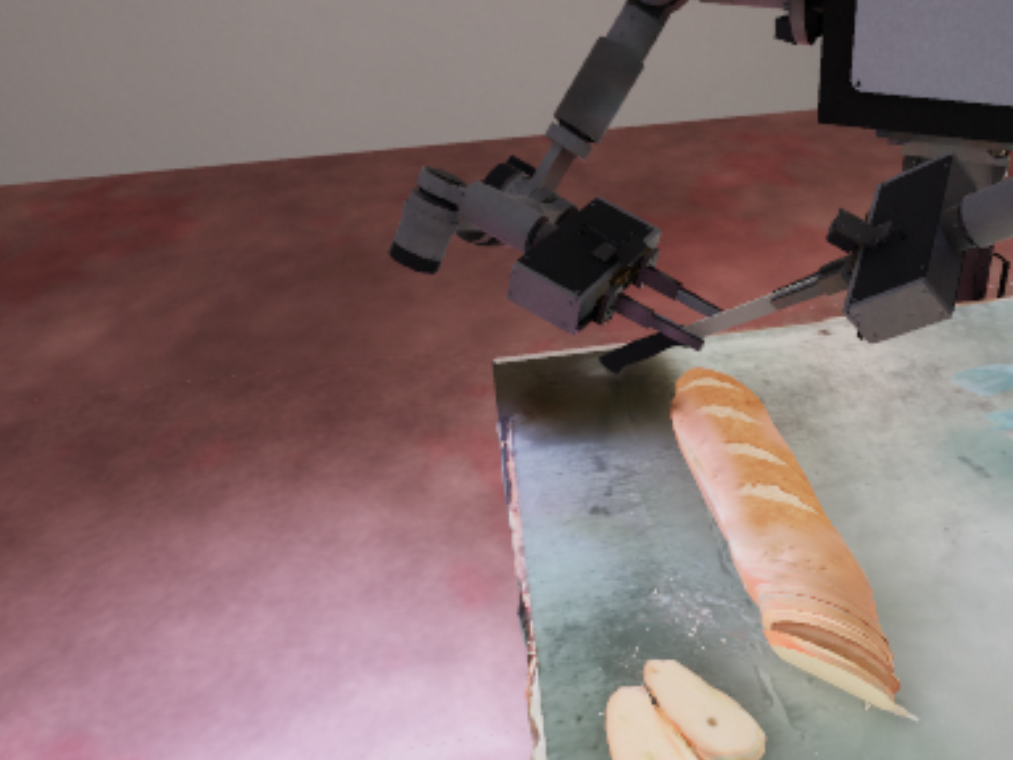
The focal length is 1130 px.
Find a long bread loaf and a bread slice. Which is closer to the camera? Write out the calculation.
Long bread loaf: pixel (779, 529), depth ≈ 110.0 cm
Bread slice: pixel (684, 703), depth ≈ 97.5 cm
Depths: 97.5 < 110.0
Closer: bread slice
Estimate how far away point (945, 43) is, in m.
1.192
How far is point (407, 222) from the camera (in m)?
1.142
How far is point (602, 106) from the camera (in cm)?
137.9
